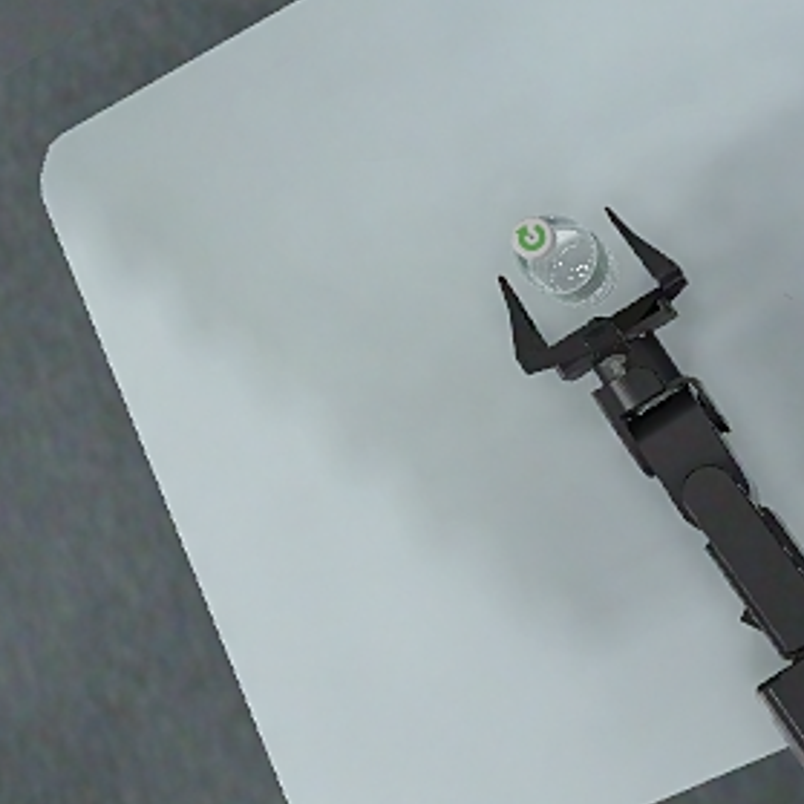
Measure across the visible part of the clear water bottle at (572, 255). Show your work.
True size ≈ 5.7 cm
Endpoints: (544, 290), (590, 233)
Size in the image = √((590 - 544)² + (290 - 233)²) = 73 px
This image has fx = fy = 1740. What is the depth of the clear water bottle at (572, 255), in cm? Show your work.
Depth = focal length · true size / size in the image = 1740 · 5.7 / 73 = 135.9 cm
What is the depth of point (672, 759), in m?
1.408
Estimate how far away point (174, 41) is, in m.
2.459
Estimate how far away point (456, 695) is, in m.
1.477
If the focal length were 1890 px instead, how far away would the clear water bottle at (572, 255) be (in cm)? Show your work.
Depth = focal length · true size / size in the image = 1890 · 5.7 / 73 = 147.6 cm
